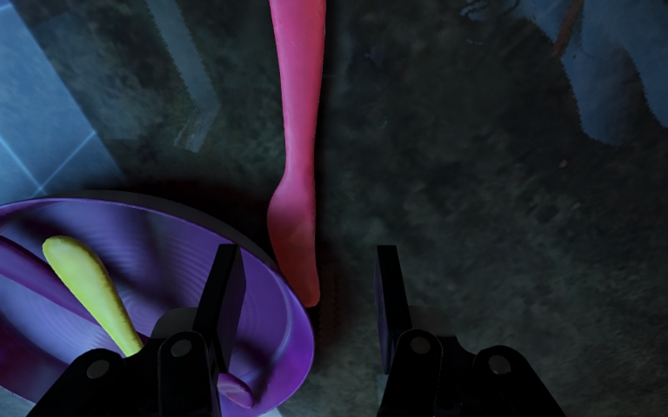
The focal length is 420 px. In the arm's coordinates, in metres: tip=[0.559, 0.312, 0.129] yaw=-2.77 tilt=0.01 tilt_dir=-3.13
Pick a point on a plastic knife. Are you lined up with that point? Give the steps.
Plastic knife: at (296, 214)
Spot straight below the gripper: (313, 199)
Offset right in the picture ≈ -0.007 m
Offset up in the picture ≈ -0.008 m
Picture right, in the arm's axes = (cos(yaw), sin(yaw)) = (cos(-2.77), sin(-2.77)) = (-0.932, -0.363)
Picture up, in the arm's axes = (-sin(yaw), cos(yaw)) = (0.363, -0.932)
Move = offset right × picture right + offset up × picture up = -0.007 × (-0.932, -0.363) + (-0.008) × (0.363, -0.932) = (0.004, 0.010) m
Target = tip + move = (0.559, 0.312) + (0.004, 0.010) = (0.563, 0.322) m
Length of the move = √(0.004² + 0.010²) = 0.011 m
Lined up (within 0.02 m)? 0.011 < 0.02, so yes
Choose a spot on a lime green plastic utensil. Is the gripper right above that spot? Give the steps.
Lime green plastic utensil: at (117, 325)
Spot straight below the gripper: (313, 199)
Offset right in the picture ≈ -0.093 m
Offset up in the picture ≈ -0.058 m
Picture right, in the arm's axes = (cos(yaw), sin(yaw)) = (cos(-2.77), sin(-2.77)) = (-0.932, -0.363)
Picture up, in the arm's axes = (-sin(yaw), cos(yaw)) = (0.363, -0.932)
Move = offset right × picture right + offset up × picture up = -0.093 × (-0.932, -0.363) + (-0.058) × (0.363, -0.932) = (0.066, 0.088) m
Target = tip + move = (0.559, 0.312) + (0.066, 0.088) = (0.625, 0.400) m
Length of the move = √(0.066² + 0.088²) = 0.110 m
Lined up (within 0.02 m)? 0.110 ≥ 0.02, so no
